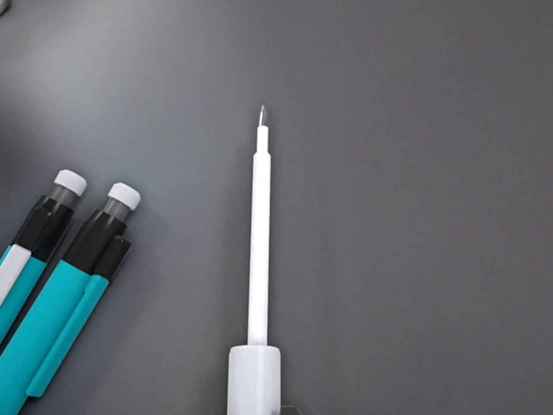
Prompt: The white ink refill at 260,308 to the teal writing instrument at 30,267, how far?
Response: It comes to 59 millimeters.

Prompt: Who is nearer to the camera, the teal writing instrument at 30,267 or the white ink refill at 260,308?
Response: the white ink refill

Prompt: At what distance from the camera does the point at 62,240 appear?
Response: That's 149 millimeters.

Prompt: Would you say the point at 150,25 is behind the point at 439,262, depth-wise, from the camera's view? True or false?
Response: true

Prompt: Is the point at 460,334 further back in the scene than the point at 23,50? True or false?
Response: false

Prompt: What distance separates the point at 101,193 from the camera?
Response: I'd say 152 millimeters.

